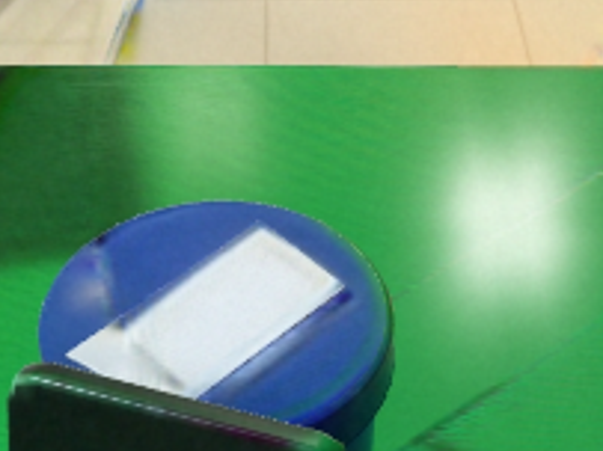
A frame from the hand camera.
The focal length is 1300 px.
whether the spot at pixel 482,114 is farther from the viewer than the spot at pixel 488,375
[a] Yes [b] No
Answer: a
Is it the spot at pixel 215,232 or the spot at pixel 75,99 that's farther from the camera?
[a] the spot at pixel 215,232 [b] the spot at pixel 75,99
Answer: b
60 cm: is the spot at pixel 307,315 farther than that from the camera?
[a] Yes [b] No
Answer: b
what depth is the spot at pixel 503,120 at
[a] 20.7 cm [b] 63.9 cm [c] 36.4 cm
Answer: b
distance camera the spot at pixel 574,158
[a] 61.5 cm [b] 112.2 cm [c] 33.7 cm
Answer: a
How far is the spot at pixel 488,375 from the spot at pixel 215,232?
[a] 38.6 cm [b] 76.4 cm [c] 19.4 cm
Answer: c
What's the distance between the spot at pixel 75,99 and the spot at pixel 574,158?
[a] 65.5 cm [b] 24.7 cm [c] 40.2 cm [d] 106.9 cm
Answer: b
